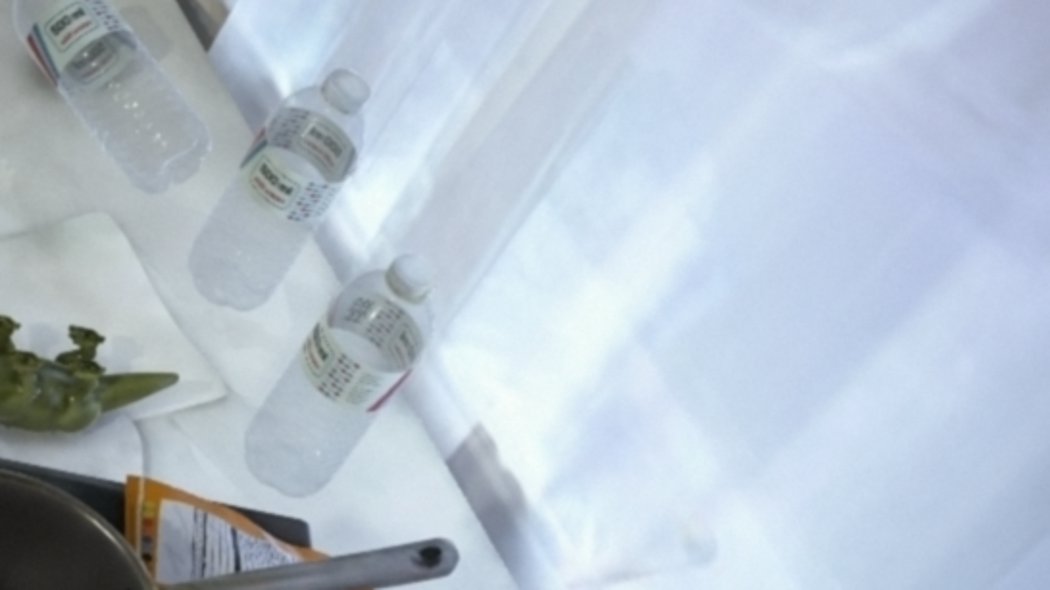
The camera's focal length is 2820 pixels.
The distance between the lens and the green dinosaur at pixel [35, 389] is 1.7 meters.
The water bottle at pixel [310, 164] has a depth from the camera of 1.7 meters.
